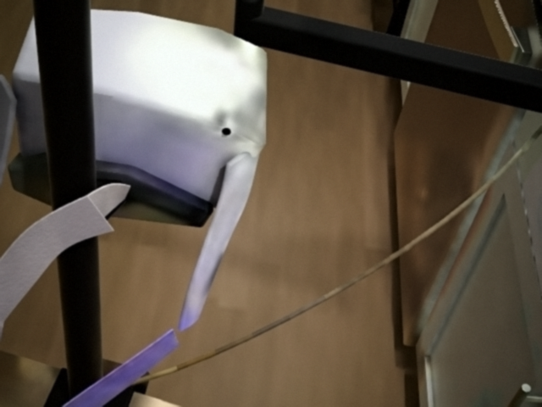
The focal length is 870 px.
**Find the distance between the headset at 167,94 and the surface at 255,197.
a. 715 centimeters b. 326 centimeters c. 149 centimeters**
c

**between the surface at 31,351 and the headset at 167,94 which is further from camera
a. the surface at 31,351 b. the headset at 167,94**
a

**What's the camera's distance to the surface at 372,219?
a. 54 centimeters b. 84 centimeters c. 131 centimeters d. 204 centimeters**
d

**What distance is the surface at 255,197 from the camera at?
a. 204 centimeters b. 326 centimeters**
a

**Would you say the surface at 271,175 is behind the surface at 532,69, depth-wise, from the camera's view?
a. No b. Yes**
b

**Which has more distance from the camera: the surface at 177,198 or the surface at 308,220?
a. the surface at 177,198 b. the surface at 308,220**
b

**How far is it from the surface at 532,69 over to the surface at 308,220?
a. 138 centimeters b. 204 centimeters**
a

